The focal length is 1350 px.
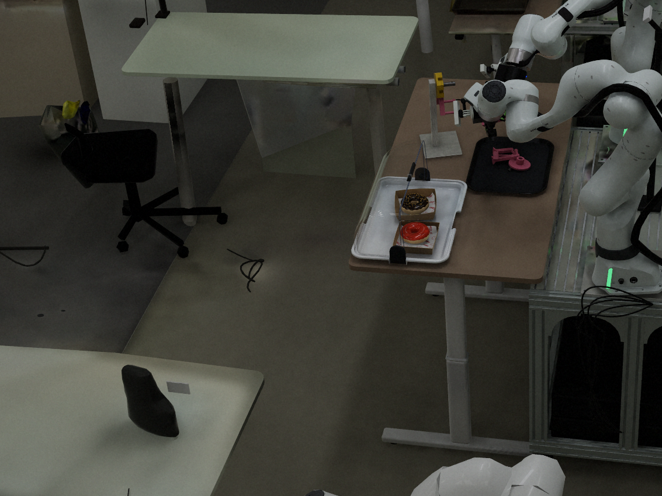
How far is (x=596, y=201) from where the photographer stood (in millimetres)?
3908

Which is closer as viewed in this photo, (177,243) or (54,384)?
(54,384)

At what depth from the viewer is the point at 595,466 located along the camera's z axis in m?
4.63

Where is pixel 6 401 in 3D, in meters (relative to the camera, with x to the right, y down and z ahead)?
(-0.907, 0.428, 3.789)

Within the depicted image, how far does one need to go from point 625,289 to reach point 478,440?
35.63 inches

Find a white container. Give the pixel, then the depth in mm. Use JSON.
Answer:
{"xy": [373, 235], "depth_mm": 4122}

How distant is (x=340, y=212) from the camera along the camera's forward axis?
602.2 cm

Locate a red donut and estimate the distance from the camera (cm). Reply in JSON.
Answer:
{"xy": [418, 236], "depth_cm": 419.9}

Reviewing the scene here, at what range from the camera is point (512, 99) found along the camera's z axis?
157.40 inches

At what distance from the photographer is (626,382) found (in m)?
4.32

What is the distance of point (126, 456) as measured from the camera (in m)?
3.57

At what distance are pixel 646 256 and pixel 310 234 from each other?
82.92 inches

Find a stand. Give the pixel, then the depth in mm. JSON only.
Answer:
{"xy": [444, 148], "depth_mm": 4665}

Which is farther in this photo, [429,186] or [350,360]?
[350,360]

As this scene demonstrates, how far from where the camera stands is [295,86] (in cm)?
602.1

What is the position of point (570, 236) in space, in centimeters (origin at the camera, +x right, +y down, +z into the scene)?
(78.3, -3.7, 441.8)

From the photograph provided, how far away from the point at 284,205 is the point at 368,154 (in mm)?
547

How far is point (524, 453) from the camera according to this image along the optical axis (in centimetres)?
466.4

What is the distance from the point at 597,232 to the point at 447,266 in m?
0.46

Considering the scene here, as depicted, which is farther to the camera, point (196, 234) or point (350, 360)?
point (196, 234)
